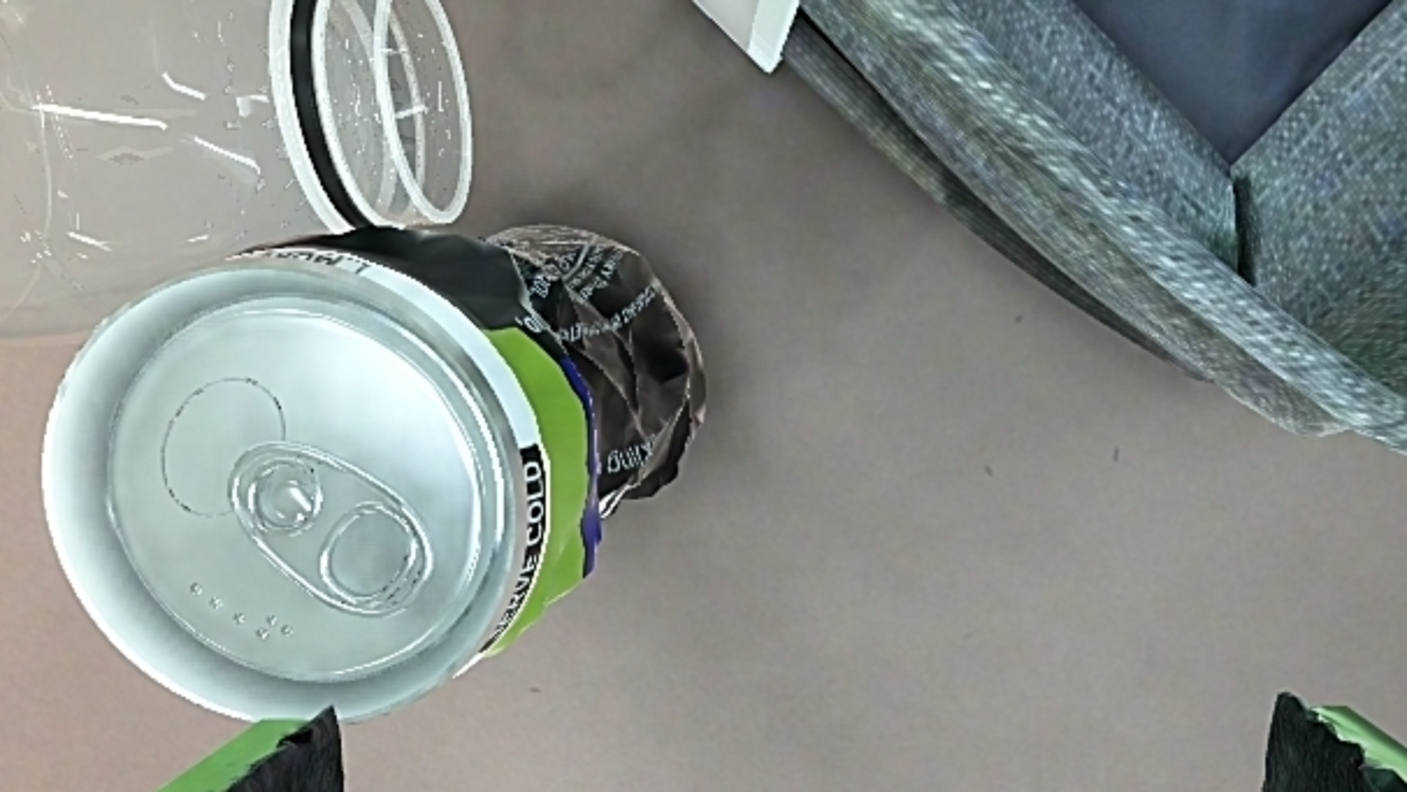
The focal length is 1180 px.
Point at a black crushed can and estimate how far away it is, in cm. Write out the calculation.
Location: (400, 444)
Edges: (303, 234), (455, 675)
Size in pixels = √((455 - 303)² + (675 - 234)²) = 466 px
Actual size ≈ 5.5 cm
Depth = focal length · actual size / size in pixels = 1180 · 5.5 / 466 = 13.9 cm
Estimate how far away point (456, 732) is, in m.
0.294
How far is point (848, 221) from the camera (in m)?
0.245
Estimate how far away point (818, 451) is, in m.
0.263
